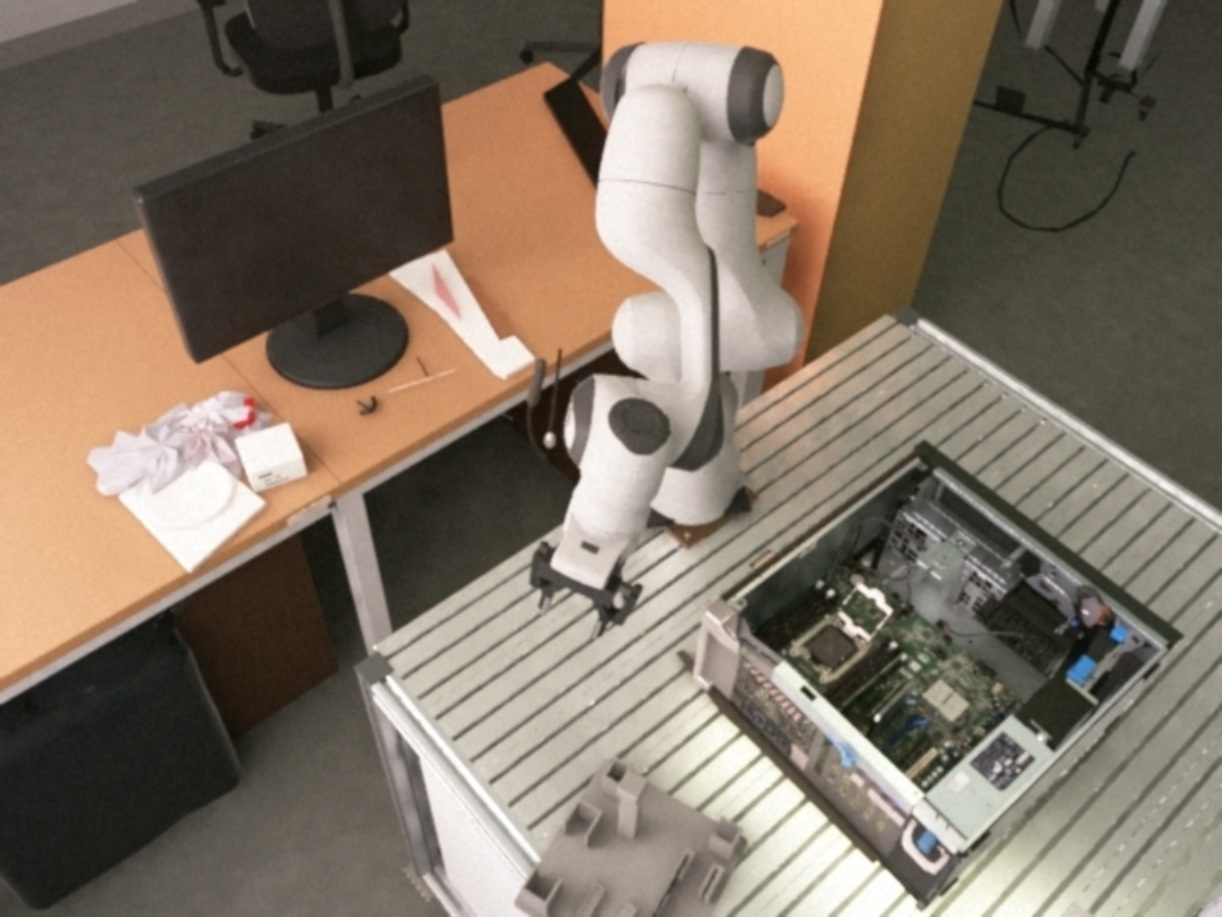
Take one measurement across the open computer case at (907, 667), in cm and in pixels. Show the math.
Physical span ≈ 48.6 cm
Edge pixels: (792, 784), (1044, 530)
Span in the image = sqrt((1044 - 792)^2 + (784 - 530)^2) = 358 px
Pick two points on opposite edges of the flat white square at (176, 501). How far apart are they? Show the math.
Physical span ≈ 13.9 cm
Edge pixels: (146, 514), (230, 480)
Span in the image = sqrt((230 - 146)^2 + (514 - 480)^2) = 91 px
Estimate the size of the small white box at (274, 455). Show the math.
Physical span ≈ 9.0 cm
Edge pixels: (245, 466), (298, 448)
Span in the image = sqrt((298 - 245)^2 + (466 - 448)^2) = 56 px
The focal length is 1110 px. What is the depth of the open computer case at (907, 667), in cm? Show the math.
Depth = focal length * physical span / span in the image = 1110 * 48.6 / 358 = 150.7 cm
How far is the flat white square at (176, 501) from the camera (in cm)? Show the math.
Depth = focal length * physical span / span in the image = 1110 * 13.9 / 91 = 169.5 cm
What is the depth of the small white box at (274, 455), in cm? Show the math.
Depth = focal length * physical span / span in the image = 1110 * 9.0 / 56 = 178.4 cm
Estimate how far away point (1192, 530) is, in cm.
173.7
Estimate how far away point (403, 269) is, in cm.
222.2
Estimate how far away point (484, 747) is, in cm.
146.0
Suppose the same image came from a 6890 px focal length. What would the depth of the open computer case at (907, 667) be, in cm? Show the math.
Depth = focal length * physical span / span in the image = 6890 * 48.6 / 358 = 935.3 cm
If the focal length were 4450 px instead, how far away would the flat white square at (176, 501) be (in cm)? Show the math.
Depth = focal length * physical span / span in the image = 4450 * 13.9 / 91 = 679.7 cm
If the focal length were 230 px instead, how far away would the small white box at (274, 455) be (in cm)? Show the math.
Depth = focal length * physical span / span in the image = 230 * 9.0 / 56 = 37.0 cm
